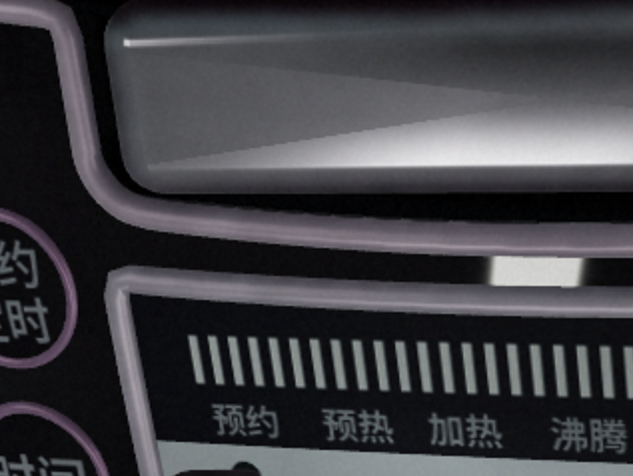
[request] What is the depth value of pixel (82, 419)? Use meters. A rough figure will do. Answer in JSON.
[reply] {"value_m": 0.16}
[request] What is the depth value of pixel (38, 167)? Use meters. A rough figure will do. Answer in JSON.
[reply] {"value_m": 0.15}
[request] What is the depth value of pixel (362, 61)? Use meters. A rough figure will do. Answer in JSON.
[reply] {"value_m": 0.14}
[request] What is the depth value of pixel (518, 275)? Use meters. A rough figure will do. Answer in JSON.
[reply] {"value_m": 0.14}
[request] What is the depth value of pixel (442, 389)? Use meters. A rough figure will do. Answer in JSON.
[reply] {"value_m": 0.14}
